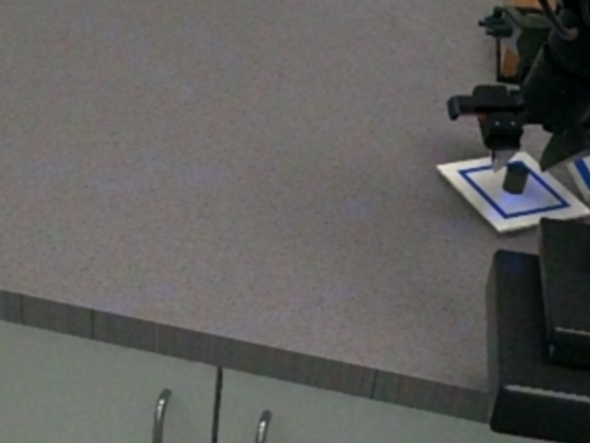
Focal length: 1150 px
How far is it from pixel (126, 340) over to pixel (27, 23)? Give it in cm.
49.1
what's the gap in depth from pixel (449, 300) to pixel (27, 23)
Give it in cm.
32.4
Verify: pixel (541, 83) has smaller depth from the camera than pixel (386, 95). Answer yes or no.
Yes.
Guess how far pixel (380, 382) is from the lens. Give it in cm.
81.0
